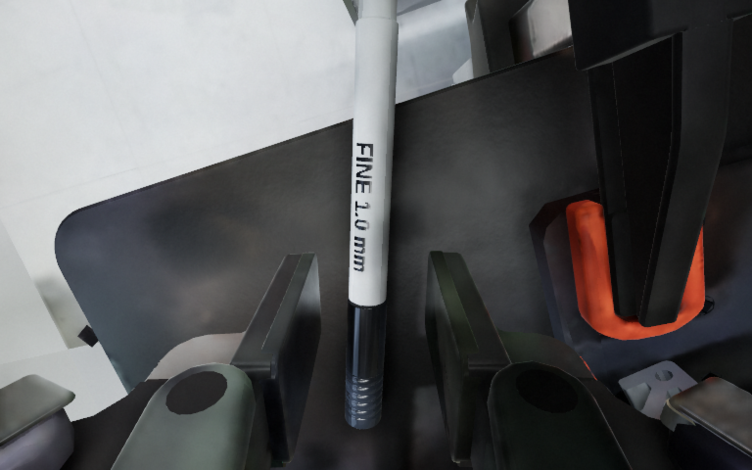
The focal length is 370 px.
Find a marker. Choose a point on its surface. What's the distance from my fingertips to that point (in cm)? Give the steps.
Where the fingertips would meet: at (372, 294), depth ≈ 9.0 cm
Marker: at (371, 24), depth ≈ 9.3 cm
Ahead = object depth - fingertip depth = 9.3 - 9.0 = 0.3 cm
Right of the fingertips ≈ 0.0 cm
Down from the fingertips ≈ -6.6 cm
Distance = √(ahead² + right² + down²) = √(0.3² + 0.0² + (-6.6)²) = 6.6 cm
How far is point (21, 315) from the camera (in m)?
1.001
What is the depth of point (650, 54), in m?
0.069
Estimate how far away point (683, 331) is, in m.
0.108
